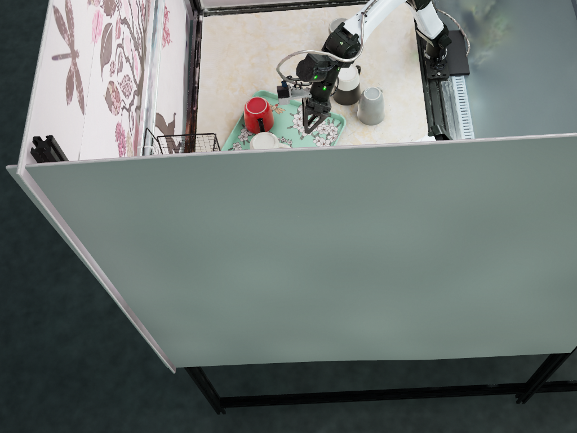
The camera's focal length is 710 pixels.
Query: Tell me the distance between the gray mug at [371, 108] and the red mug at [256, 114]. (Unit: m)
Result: approximately 0.34m
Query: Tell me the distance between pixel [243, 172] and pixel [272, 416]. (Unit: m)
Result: approximately 1.64m
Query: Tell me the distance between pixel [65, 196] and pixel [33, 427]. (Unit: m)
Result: approximately 1.75m
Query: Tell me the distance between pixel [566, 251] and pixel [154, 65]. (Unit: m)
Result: approximately 1.05m
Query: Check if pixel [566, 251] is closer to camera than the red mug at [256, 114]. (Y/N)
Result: Y
